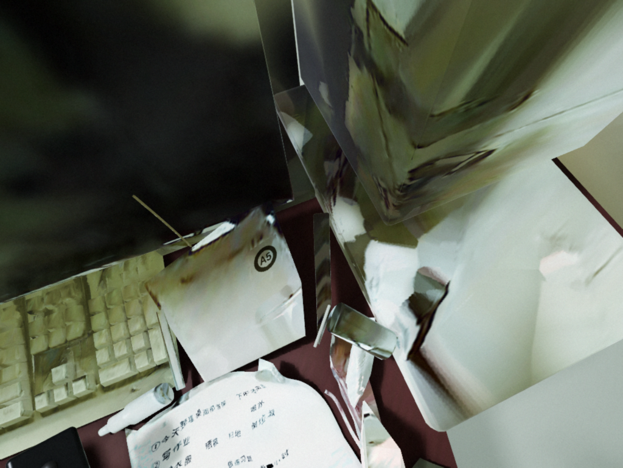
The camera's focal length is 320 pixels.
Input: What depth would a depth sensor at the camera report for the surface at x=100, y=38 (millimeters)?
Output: 163 mm
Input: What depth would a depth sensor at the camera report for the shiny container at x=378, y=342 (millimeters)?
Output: 295 mm
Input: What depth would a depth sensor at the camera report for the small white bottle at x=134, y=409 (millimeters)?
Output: 323 mm
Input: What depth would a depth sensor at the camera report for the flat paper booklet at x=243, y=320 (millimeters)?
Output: 342 mm
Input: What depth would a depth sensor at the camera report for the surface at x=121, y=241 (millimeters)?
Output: 320 mm
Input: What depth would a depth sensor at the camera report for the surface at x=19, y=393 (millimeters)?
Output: 328 mm
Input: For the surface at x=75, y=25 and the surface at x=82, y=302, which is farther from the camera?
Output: the surface at x=82, y=302
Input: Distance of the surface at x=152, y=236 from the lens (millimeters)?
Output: 331 mm
